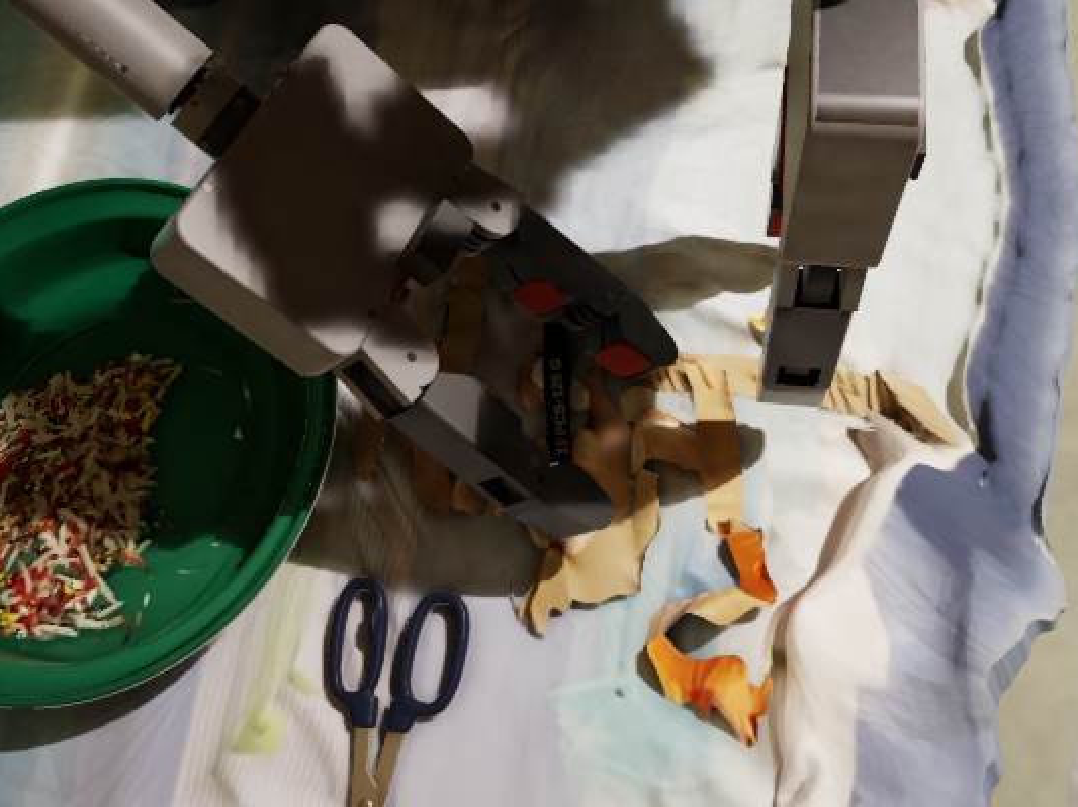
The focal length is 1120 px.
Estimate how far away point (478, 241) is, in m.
0.689
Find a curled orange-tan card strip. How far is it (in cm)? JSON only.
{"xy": [723, 688], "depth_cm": 68.4}
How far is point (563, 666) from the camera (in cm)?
72.0
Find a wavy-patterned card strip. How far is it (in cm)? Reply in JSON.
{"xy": [899, 405], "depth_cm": 73.1}
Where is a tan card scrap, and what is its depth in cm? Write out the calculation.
Position in the image: (668, 437)
Opposite edges: (629, 442), (697, 440)
Size in the image = √((697 - 629)² + (442 - 440)²) = 68 px
True size ≈ 4.6 cm
Distance from the camera = focal length × true size / size in the image = 1120 × 4.6 / 68 = 75.8 cm
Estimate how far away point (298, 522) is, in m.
0.705
